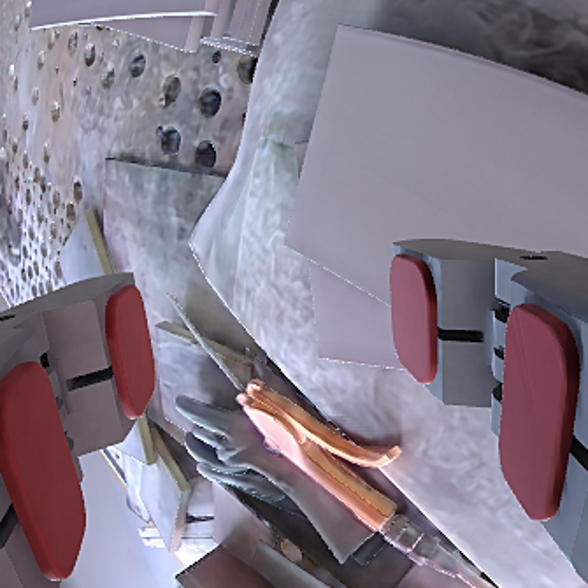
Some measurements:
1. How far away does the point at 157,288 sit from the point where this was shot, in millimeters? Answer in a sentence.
Relative to the camera, the point at 157,288 sits at a depth of 478 millimeters.
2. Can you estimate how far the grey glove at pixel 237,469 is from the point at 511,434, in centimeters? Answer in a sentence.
The Euclidean distance from the point at 511,434 to the grey glove at pixel 237,469 measures 34.4 centimeters.
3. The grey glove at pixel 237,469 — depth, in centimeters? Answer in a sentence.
The grey glove at pixel 237,469 has a depth from the camera of 38.6 centimeters.
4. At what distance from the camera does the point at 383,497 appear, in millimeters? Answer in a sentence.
The point at 383,497 is at a depth of 318 millimeters.
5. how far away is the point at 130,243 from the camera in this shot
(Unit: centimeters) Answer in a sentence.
The depth of the point at 130,243 is 49.3 centimeters.
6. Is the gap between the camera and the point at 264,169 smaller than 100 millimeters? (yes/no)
No.
